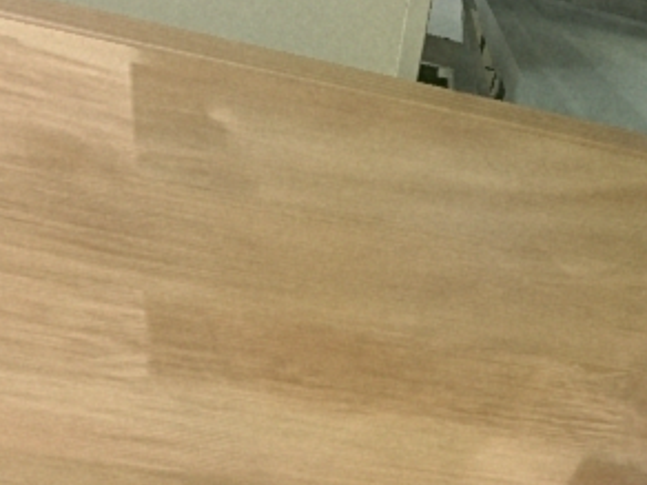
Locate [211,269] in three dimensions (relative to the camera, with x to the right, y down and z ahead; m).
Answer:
(-0.039, 0.011, 0.243)

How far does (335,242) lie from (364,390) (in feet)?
0.245

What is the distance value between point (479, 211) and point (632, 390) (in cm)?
11.4

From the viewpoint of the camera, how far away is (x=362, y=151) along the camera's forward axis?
0.682 feet

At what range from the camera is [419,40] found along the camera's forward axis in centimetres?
24.9

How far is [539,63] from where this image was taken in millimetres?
333

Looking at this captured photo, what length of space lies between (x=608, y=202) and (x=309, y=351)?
0.136 metres

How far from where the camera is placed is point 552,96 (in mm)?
265

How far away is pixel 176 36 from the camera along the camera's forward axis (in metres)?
0.217

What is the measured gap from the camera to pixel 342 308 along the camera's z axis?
0.242 meters

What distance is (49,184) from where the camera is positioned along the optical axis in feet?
0.780

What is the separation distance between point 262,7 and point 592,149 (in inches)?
10.53

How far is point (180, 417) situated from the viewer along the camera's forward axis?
0.286 m

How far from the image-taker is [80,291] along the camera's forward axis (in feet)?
0.850

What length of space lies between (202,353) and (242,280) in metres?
0.043

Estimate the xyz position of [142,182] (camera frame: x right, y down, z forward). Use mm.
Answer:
(-59, -20, 230)

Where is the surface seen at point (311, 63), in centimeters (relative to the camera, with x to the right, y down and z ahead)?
(-0.1, -6.2, 21.6)

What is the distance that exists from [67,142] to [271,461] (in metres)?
0.164
